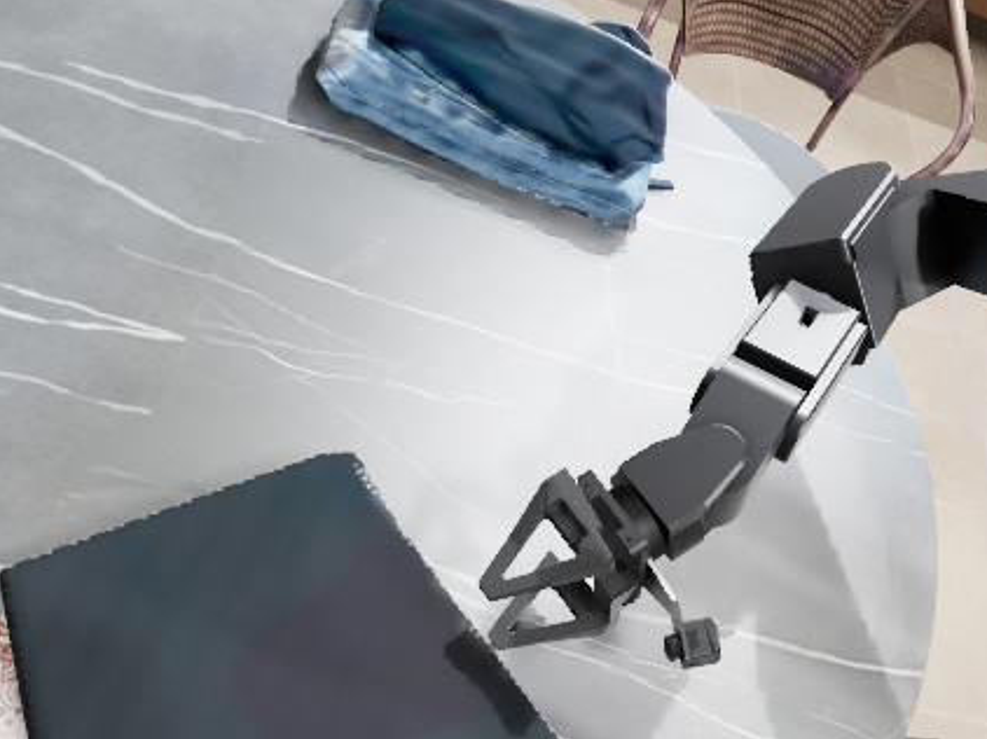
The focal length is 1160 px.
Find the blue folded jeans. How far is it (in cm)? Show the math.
Position in the image: (398, 108)
Endpoints: (332, 24), (633, 231)
Size in pixels = √((633 - 332)² + (231 - 24)²) = 365 px
Actual size ≈ 34.0 cm
Depth = focal length · actual size / size in pixels = 1160 · 34.0 / 365 = 108.1 cm
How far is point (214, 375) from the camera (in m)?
0.86
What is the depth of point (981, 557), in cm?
222.4
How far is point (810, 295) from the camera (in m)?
0.87
